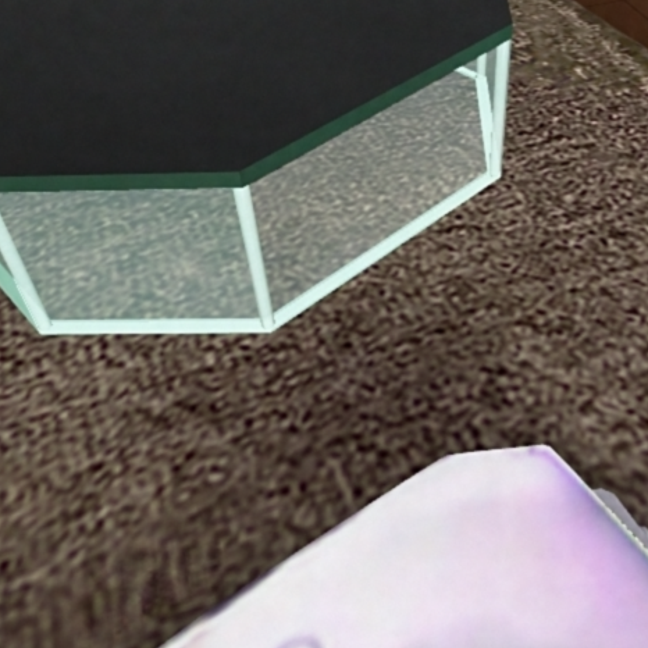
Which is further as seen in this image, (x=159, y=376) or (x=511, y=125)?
(x=511, y=125)

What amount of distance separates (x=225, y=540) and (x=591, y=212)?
0.108 m

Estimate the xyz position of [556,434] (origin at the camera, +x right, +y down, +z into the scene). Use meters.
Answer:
(0.041, 0.019, 0.138)

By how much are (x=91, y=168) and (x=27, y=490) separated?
5.6 centimetres

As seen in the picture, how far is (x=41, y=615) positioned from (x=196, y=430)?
1.48 inches

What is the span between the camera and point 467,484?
0.364ft

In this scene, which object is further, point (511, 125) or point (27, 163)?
point (511, 125)

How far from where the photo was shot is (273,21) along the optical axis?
16.7cm

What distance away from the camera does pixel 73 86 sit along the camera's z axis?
15.5 centimetres

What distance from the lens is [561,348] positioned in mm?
151

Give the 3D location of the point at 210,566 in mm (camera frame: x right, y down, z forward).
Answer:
(-18, 38, 128)

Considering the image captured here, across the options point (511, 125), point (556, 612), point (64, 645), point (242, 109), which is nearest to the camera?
point (556, 612)

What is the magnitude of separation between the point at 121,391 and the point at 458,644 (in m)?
0.081

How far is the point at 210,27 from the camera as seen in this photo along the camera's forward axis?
16.8 cm

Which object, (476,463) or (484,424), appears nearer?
(476,463)

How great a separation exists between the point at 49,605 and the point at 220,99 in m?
0.090

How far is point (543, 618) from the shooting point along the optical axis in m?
0.101

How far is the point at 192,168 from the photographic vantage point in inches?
5.20

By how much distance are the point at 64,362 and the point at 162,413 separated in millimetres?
26

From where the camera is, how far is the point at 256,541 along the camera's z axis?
13.0cm

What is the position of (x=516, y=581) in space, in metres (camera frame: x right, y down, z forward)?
(0.025, 0.033, 0.104)

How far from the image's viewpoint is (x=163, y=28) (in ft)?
0.555

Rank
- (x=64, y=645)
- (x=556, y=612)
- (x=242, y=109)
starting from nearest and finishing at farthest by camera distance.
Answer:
(x=556, y=612), (x=64, y=645), (x=242, y=109)
